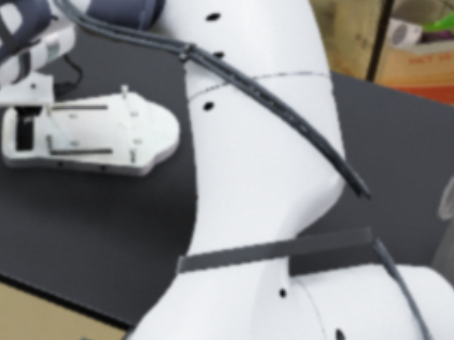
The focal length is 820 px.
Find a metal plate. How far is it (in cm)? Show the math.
Position in the image: (135, 149)
Edge pixels: (3, 121), (178, 134)
Size in pixels = sqrt((178 - 3)^2 + (134 - 121)^2) = 175 px
Actual size: about 28.1 cm
Depth = focal length * actual size / size in pixels = 820 * 28.1 / 175 = 131.7 cm
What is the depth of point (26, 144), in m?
1.311
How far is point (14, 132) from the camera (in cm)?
130.0
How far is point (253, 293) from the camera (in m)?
0.542
